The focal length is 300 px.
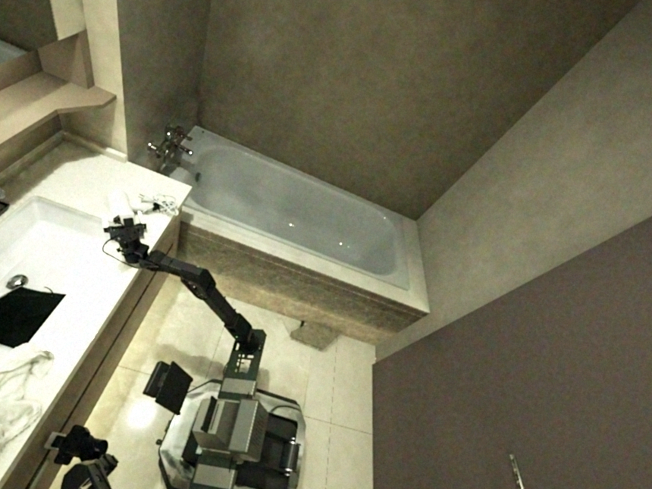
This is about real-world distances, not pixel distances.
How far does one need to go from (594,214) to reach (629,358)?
0.547m

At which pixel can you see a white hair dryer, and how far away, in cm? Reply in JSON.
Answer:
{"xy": [118, 198], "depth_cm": 101.3}

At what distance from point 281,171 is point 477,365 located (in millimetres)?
1600

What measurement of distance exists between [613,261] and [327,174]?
1.557 m

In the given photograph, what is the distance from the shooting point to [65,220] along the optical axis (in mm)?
1023

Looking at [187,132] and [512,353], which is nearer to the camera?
[512,353]

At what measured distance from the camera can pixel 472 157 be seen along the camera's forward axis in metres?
1.991

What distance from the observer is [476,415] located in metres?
1.319

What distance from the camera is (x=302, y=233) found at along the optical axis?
2336 mm

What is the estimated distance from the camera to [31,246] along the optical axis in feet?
3.186

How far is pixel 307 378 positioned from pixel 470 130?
183.8cm

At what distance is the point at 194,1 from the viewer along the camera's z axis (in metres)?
1.282

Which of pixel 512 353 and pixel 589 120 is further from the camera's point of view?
pixel 589 120

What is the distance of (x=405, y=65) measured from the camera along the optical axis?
1630mm

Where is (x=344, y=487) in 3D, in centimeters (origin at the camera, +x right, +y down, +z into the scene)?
(9.1, 134.1, 164.8)

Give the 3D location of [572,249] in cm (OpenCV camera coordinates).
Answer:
(96.0, 2.1, 125.8)

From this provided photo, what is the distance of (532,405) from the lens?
1142mm

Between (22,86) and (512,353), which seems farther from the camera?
(512,353)
